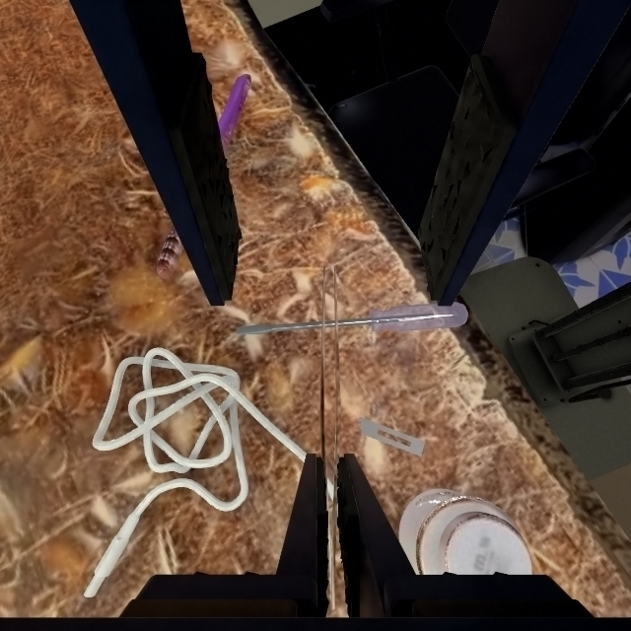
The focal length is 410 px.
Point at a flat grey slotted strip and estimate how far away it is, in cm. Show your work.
Position in the image: (366, 426)
Endpoints: (360, 425), (422, 449)
Apparent size = sqrt((422 - 360)^2 + (449 - 425)^2) = 66 px
Physical size: about 4.0 cm
Distance from the camera = focal length * physical size / apparent size = 410 * 4.0 / 66 = 24.8 cm
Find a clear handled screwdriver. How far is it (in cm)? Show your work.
Position in the image: (435, 313)
Endpoints: (402, 305), (404, 331)
Apparent size = sqrt((404 - 402)^2 + (331 - 305)^2) = 26 px
Physical size: about 1.6 cm
Distance from the camera = focal length * physical size / apparent size = 410 * 1.6 / 26 = 25.2 cm
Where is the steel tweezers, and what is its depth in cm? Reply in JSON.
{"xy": [331, 574], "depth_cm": 14.3}
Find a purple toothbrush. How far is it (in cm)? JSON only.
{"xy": [243, 87], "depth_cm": 32.4}
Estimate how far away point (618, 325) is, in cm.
72.9
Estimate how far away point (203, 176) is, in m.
0.080
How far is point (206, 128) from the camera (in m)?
0.082
